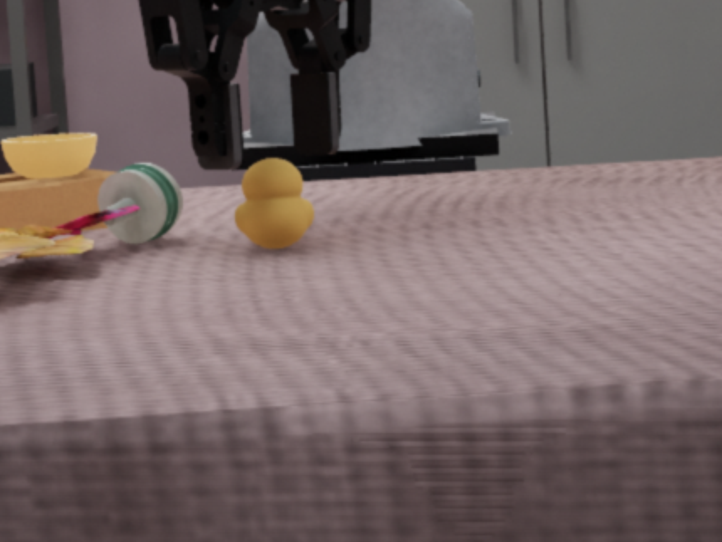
(1) Can you measure the colourful feather shuttlecock at x=150, y=202 to the yellow bowl at x=61, y=155? (Unit: centimetres) Return JSON.
Solution: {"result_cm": 11.2}
(2) Can you measure the yellow chick toy at x=264, y=190 to the spot at x=235, y=59? (Unit: centimetres) Return JSON.
Solution: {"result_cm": 6.4}
(3) Can you measure the spot at x=291, y=34 to the spot at x=214, y=12? (Unit: centimetres) Return JSON.
Solution: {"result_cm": 6.3}
(4) Can you measure the spot at x=444, y=20 to the spot at x=408, y=126? (Unit: centimetres) Return JSON.
Solution: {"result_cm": 7.7}
(5) Can you measure the spot at x=449, y=109 to the spot at x=155, y=173? (Unit: centimetres) Return JSON.
Solution: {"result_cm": 44.9}
(6) What's the range from the camera to the yellow chick toy at x=264, y=190? (Unit: centimetres) Return JSON.
Solution: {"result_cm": 111.1}
